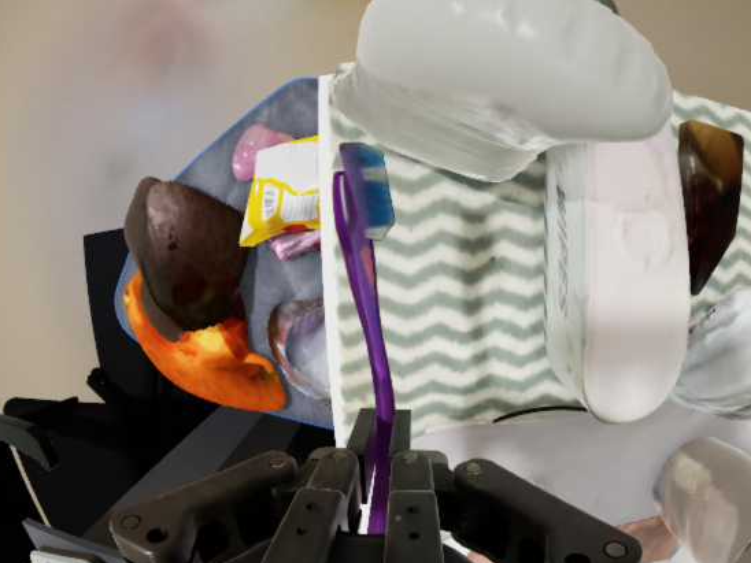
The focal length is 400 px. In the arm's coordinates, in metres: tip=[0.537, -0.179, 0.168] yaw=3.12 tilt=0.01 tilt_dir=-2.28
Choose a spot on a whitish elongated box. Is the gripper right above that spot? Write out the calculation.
Whitish elongated box: at (637, 199)
Spot straight below the gripper: (396, 368)
Gap right in the picture ≈ 0.116 m
Gap up in the picture ≈ 0.100 m
Picture right, in the arm's axes = (cos(yaw), sin(yaw)) = (cos(3.12), sin(3.12)) = (-1.000, 0.022)
Picture up, in the arm's axes = (-sin(yaw), cos(yaw)) = (-0.022, -1.000)
Move = gap right * picture right + gap up * picture up = 0.116 * (-1.000, 0.022) + 0.100 * (-0.022, -1.000) = (-0.118, -0.097) m
Target = tip + move = (0.537, -0.179) + (-0.118, -0.097) = (0.419, -0.276) m
Distance to move = sqrt((-0.118)^2 + (-0.097)^2) = 0.153 m
Lined up (within 0.02 m)? 0.153 >= 0.02, so no
